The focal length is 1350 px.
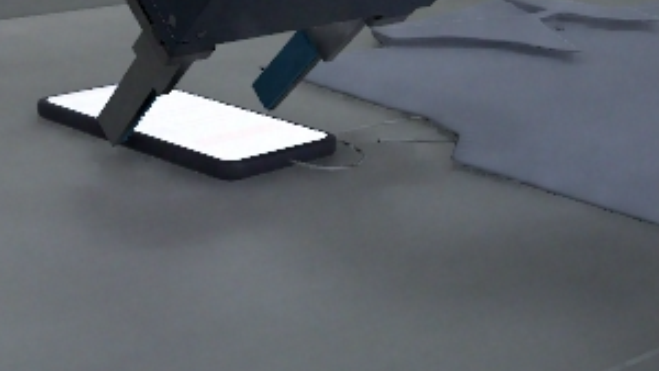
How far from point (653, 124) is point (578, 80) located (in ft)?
0.30

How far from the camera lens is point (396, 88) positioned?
0.75m

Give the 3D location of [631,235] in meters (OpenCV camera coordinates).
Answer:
(0.120, 0.020, 0.551)

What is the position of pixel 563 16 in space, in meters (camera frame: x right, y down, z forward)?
(0.158, -0.114, 0.937)

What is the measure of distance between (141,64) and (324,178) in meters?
0.10

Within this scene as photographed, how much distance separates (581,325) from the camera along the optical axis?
462mm

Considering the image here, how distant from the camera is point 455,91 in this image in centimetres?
74.1

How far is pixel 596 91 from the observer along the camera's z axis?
0.75m

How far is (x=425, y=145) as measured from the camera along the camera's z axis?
665 millimetres

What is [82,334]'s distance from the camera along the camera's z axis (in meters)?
0.44

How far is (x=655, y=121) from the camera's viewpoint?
2.275 feet

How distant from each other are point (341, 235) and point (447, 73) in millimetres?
267

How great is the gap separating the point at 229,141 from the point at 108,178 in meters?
0.06

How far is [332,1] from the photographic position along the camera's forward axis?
578 mm

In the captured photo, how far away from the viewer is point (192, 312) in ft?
1.50

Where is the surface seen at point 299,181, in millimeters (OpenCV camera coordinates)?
(-13, -2, 604)
